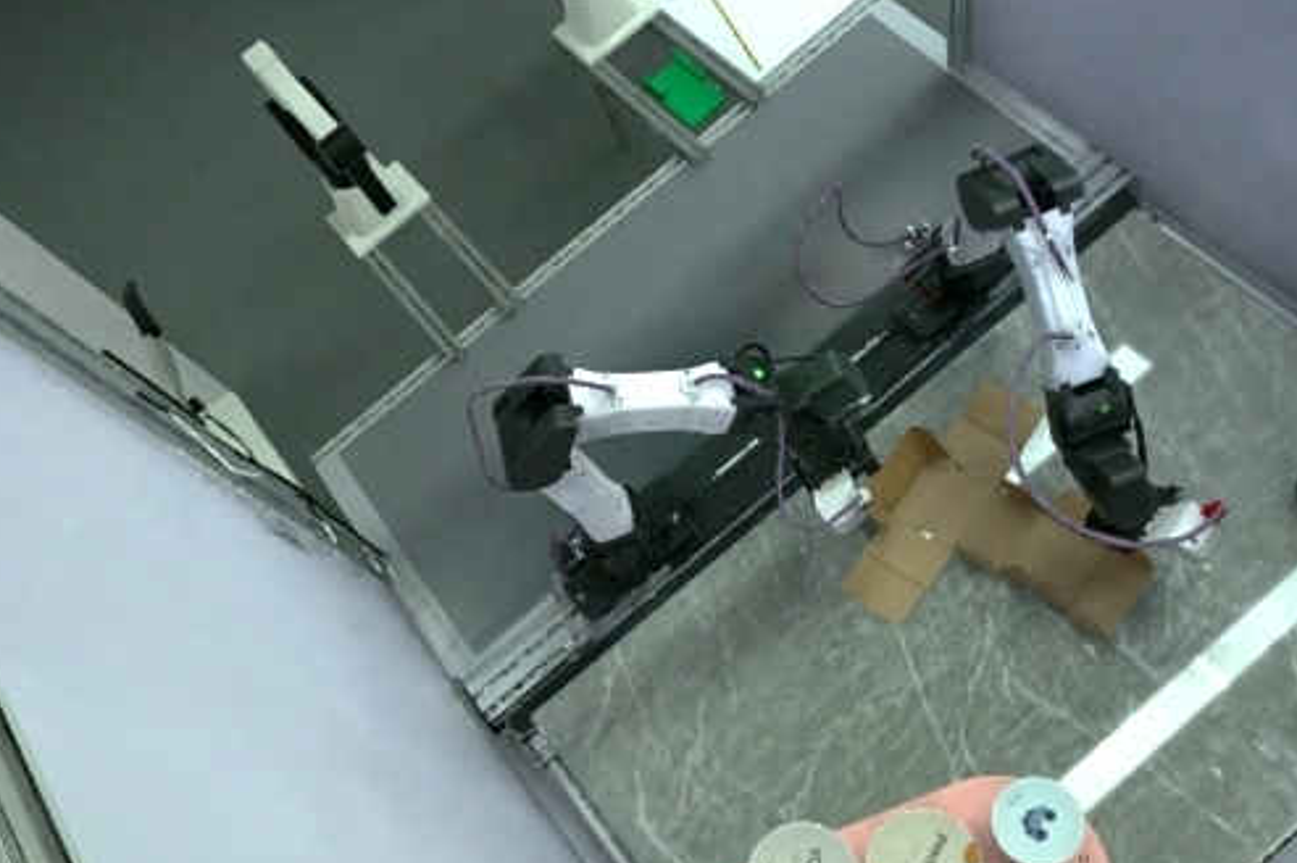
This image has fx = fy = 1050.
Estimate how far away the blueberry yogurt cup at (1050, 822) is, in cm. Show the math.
True span ≈ 7.1 cm
Opposite edges: (992, 822), (1083, 822)
Apparent span = 1083 - 992 = 91 px
Distance from the camera = focal length × true span / apparent span = 1050 × 7.1 / 91 = 81.9 cm
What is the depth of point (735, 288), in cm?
159.5
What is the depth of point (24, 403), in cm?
91.3
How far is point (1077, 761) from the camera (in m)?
1.25
